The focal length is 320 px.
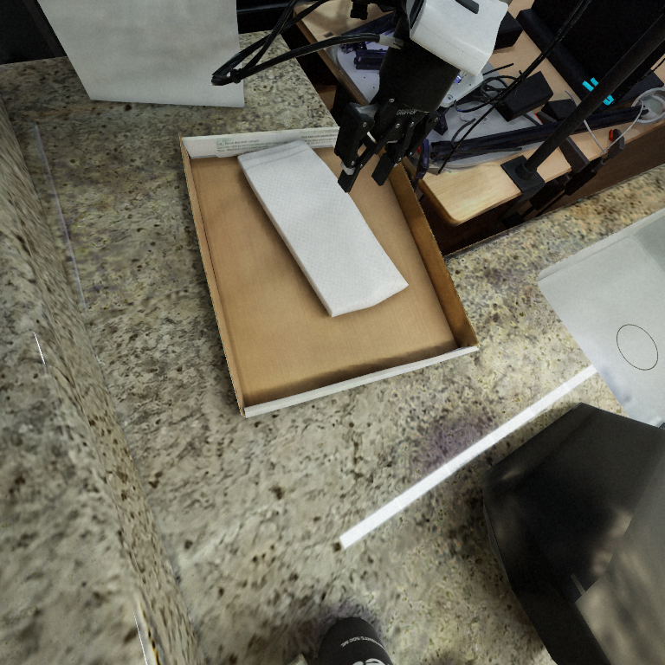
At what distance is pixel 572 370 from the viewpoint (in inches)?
19.58

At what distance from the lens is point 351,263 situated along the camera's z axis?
44.0 centimetres

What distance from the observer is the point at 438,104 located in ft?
1.081

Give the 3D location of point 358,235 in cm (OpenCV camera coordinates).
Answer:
(3.7, -14.0, 45.4)

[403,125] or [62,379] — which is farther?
[403,125]

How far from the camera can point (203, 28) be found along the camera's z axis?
42.7 centimetres

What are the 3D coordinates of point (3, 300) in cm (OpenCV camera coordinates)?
(-28.8, -2.8, 27.6)

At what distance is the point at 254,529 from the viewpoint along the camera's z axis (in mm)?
357

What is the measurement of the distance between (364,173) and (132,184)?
1.183 ft

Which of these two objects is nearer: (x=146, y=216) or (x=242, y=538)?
(x=242, y=538)

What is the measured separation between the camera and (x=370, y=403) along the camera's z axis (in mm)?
424

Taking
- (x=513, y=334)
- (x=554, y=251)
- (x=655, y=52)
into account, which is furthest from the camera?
(x=655, y=52)

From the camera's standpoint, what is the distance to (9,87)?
47.3 cm

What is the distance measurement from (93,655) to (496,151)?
924 millimetres

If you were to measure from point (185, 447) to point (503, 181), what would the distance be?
82.7 cm

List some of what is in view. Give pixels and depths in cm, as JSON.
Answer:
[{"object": "white towel", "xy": [310, 230], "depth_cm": 44.9}]

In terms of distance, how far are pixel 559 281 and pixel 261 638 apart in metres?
0.855

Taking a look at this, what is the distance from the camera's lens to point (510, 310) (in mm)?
511
